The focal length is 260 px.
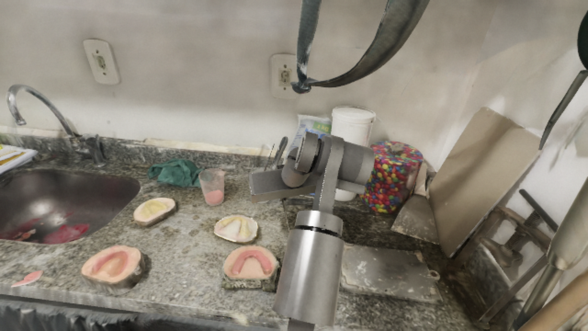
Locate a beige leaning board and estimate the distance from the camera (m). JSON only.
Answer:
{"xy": [498, 143], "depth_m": 0.565}

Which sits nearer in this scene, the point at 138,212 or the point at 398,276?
the point at 398,276

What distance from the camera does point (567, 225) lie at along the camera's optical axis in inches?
13.04

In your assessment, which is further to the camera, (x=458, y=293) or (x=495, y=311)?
(x=458, y=293)

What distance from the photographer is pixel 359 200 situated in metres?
0.819

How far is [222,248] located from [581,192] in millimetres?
632

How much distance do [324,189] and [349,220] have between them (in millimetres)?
438

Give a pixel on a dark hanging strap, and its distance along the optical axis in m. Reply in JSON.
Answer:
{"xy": [394, 31], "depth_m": 0.314}

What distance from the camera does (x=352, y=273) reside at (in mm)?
576

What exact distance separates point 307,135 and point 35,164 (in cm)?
107.6

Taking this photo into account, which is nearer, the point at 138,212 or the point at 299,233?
the point at 299,233

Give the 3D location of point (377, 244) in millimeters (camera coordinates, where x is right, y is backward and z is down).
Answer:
(213, -668, 201)

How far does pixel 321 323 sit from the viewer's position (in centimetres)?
27.0

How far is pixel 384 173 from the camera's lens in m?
0.710

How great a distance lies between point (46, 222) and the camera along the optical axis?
3.012ft

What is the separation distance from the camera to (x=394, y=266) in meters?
0.600

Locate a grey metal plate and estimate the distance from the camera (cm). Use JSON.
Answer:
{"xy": [356, 277], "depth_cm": 56.9}

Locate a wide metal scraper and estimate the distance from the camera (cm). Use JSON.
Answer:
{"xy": [421, 220], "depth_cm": 71.8}

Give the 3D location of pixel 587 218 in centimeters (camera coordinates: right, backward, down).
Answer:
(35.1, -31.3, 6.3)

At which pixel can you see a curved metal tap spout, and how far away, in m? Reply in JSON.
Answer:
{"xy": [15, 90], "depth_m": 0.644}

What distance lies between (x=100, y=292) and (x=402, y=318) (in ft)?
1.968

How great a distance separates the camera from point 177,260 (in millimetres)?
597
